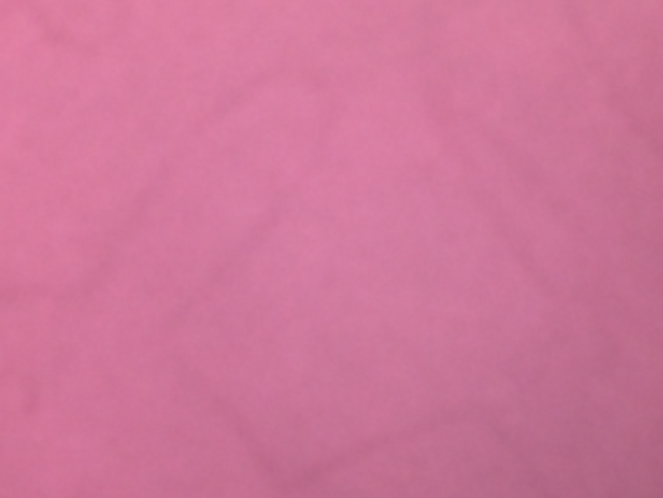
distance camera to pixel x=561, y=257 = 23 cm.
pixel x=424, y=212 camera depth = 23 cm.
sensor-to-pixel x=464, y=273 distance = 23 cm.
